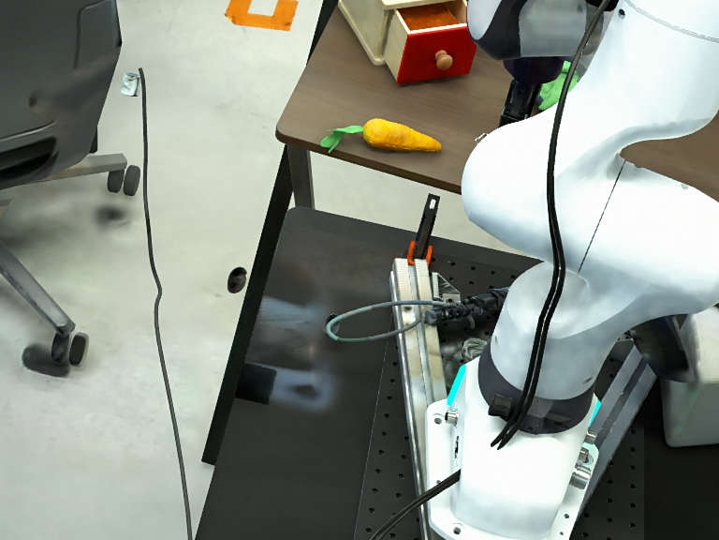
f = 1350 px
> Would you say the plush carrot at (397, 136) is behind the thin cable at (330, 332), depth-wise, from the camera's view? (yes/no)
Yes.
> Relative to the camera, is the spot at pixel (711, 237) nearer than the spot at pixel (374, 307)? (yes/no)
Yes.
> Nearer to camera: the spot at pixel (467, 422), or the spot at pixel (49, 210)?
The spot at pixel (467, 422).
